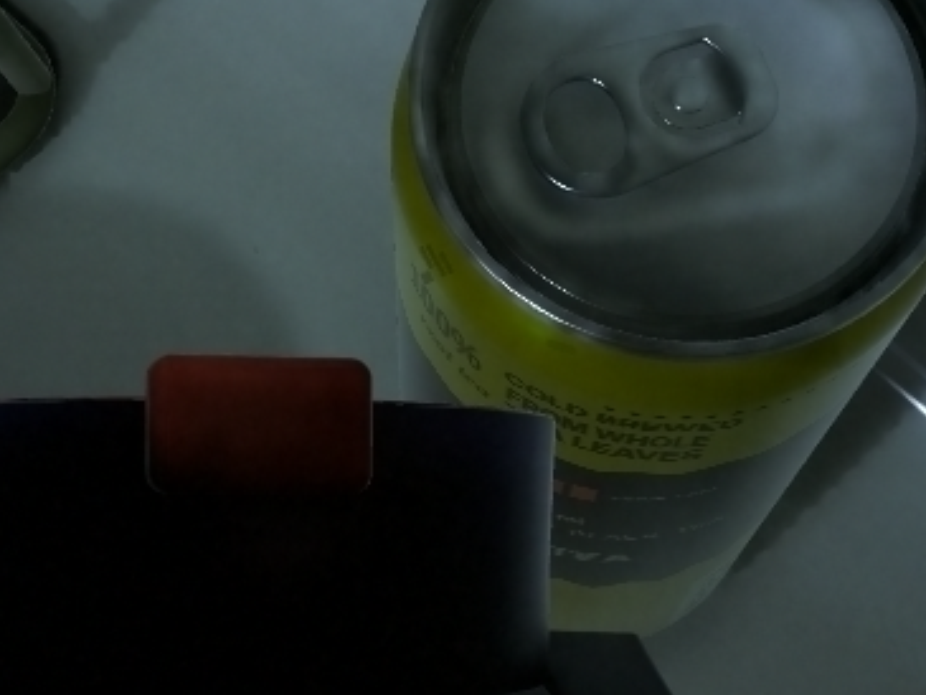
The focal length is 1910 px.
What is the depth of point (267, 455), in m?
0.09
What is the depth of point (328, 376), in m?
0.09
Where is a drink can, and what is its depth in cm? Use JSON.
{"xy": [772, 51], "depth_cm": 18.3}
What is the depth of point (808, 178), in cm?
18.0
